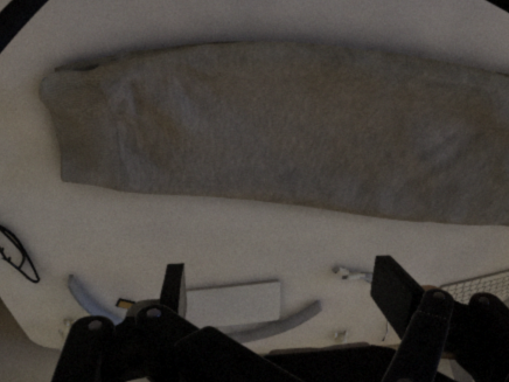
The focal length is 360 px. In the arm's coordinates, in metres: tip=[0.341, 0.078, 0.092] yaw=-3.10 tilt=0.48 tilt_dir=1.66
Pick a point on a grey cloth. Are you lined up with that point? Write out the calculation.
Grey cloth: at (245, 92)
Spot straight below the gripper: (241, 92)
Offset right in the picture: about 0.004 m
Offset up in the picture: about 0.000 m
Picture right, in the arm's axes = (cos(yaw), sin(yaw)) = (cos(-3.10), sin(-3.10)) = (-0.999, -0.042)
Picture up, in the arm's axes = (-sin(yaw), cos(yaw)) = (0.042, -0.999)
Move = offset right * picture right + offset up * picture up = 0.004 * (-0.999, -0.042) + 0.000 * (0.042, -0.999) = (-0.004, 0.000) m
New position = tip + move = (0.341, 0.078) + (-0.004, 0.000) = (0.337, 0.078) m
Length of the move = sqrt((-0.004)^2 + 0.000^2) = 0.004 m
Lined up (within 0.02 m)? 0.004 < 0.02, so yes
